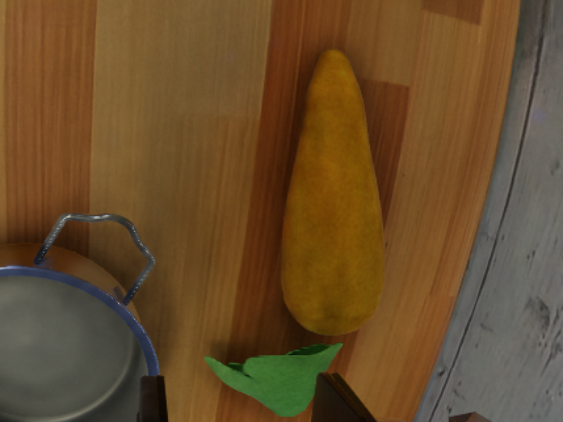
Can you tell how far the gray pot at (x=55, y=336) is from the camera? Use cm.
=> 20.9 centimetres
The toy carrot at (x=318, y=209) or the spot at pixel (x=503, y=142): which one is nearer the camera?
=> the toy carrot at (x=318, y=209)
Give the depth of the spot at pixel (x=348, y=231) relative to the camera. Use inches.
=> 7.7 inches
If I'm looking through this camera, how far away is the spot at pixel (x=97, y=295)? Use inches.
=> 6.9 inches
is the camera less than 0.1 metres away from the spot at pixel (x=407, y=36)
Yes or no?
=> no
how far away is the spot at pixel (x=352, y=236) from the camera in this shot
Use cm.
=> 19.8 centimetres
